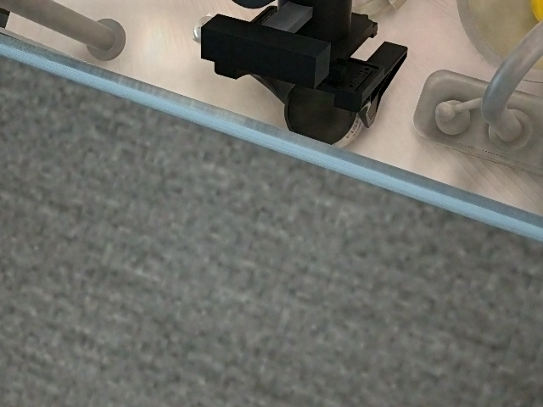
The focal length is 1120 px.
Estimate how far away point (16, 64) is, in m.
1.666
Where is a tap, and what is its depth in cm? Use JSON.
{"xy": [501, 95], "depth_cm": 78.2}
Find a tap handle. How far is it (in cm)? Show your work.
Location: (456, 116)
Edges: (458, 100), (461, 132)
Size in pixels = √((461 − 458)² + (132 − 100)²) = 32 px
True size ≈ 2.6 cm
Distance from the camera = focal length × true size / size in pixels = 1120 × 2.6 / 32 = 91.0 cm
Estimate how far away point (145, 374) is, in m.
1.557
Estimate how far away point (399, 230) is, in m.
1.454
